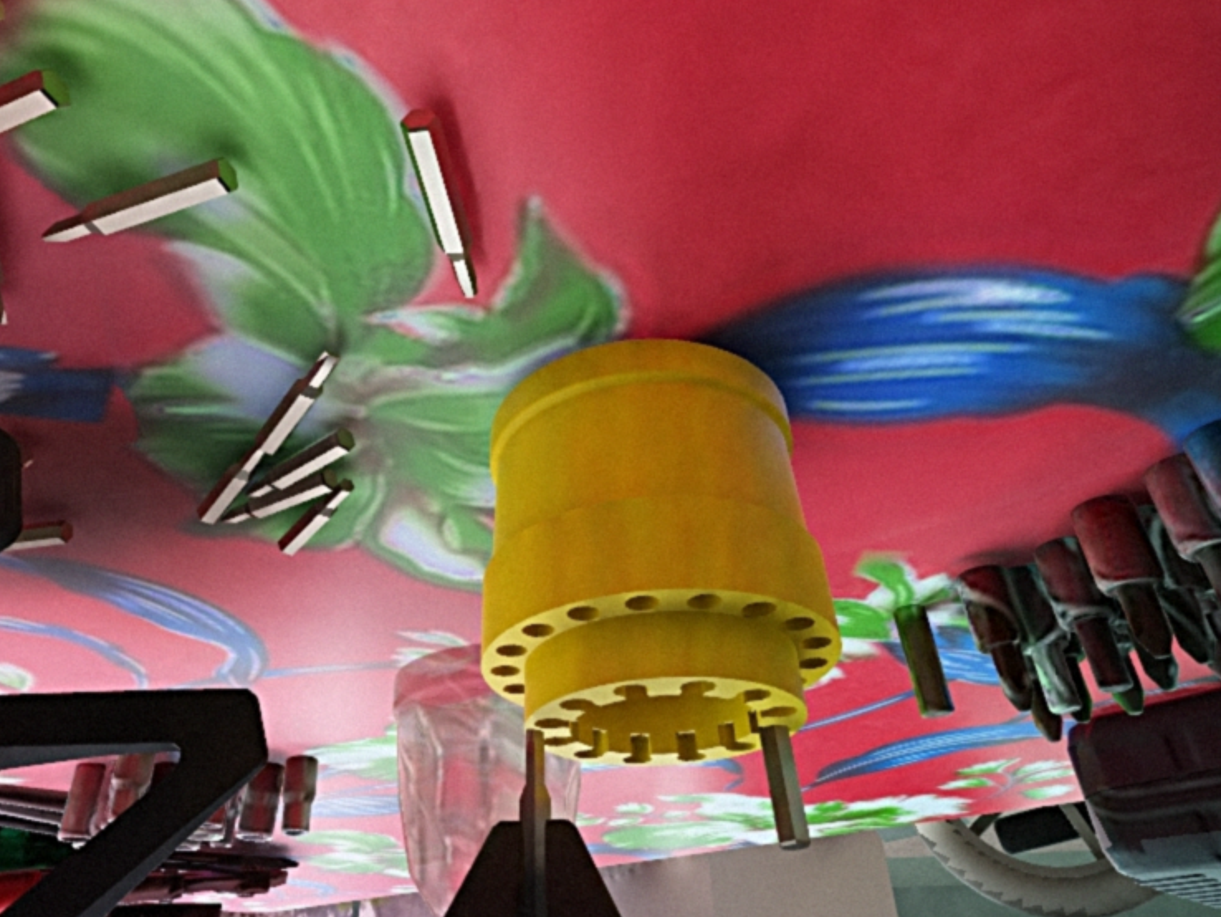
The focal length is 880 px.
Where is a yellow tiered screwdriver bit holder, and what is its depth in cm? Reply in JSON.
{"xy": [718, 611], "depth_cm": 10.9}
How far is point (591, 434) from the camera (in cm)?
12.1
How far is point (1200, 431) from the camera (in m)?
0.152
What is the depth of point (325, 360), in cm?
12.8
